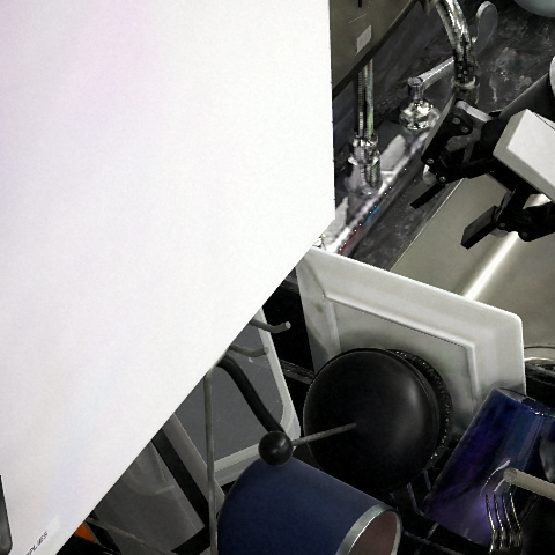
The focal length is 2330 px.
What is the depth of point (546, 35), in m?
2.269
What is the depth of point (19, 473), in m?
1.122
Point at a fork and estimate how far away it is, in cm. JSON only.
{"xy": [520, 535], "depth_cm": 155.7}
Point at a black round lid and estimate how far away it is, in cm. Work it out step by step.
Position in the image: (393, 415)
Opposite edges: (305, 398), (449, 441)
Size in pixels = sqrt((449 - 305)**2 + (441 - 398)**2) = 150 px
True size ~ 11.2 cm
Depth = focal length * true size / size in pixels = 2330 * 11.2 / 150 = 174.0 cm
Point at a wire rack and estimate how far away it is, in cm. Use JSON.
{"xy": [213, 545], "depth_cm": 153.8}
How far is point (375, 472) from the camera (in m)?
1.633
